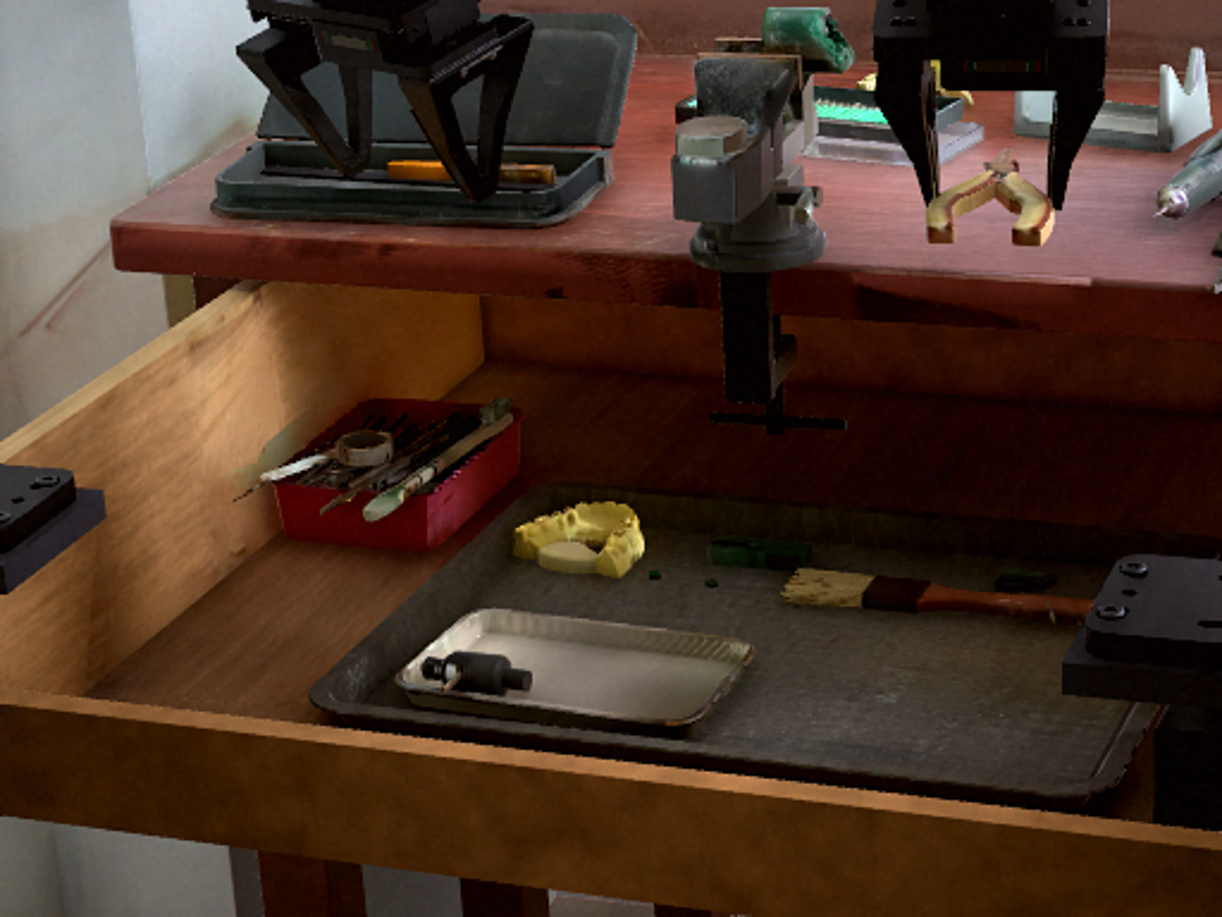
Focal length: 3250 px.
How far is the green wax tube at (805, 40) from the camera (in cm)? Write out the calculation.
True size ≈ 4.0 cm
Edge pixels: (761, 40), (844, 40)
Size in the image = 844 − 761 = 83 px
Depth = focal length × true size ÷ size in the image = 3250 × 4.0 ÷ 83 = 156.6 cm
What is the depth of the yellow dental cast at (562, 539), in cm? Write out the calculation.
True size ≈ 6.5 cm
Edge pixels: (515, 539), (643, 539)
Size in the image = 643 − 515 = 128 px
Depth = focal length × true size ÷ size in the image = 3250 × 6.5 ÷ 128 = 165.0 cm
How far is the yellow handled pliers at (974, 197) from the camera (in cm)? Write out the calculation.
True size ≈ 5.1 cm
Edge pixels: (933, 197), (1047, 197)
Size in the image = 1047 − 933 = 114 px
Depth = focal length × true size ÷ size in the image = 3250 × 5.1 ÷ 114 = 145.4 cm
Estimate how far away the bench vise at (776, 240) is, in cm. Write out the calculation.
True size ≈ 6.6 cm
Edge pixels: (690, 249), (825, 235)
Size in the image = √((825 − 690)² + (249 − 235)²) = 136 px
Depth = focal length × true size ÷ size in the image = 3250 × 6.6 ÷ 136 = 157.7 cm
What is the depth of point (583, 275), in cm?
160.9
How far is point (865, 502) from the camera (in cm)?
171.3
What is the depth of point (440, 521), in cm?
168.4
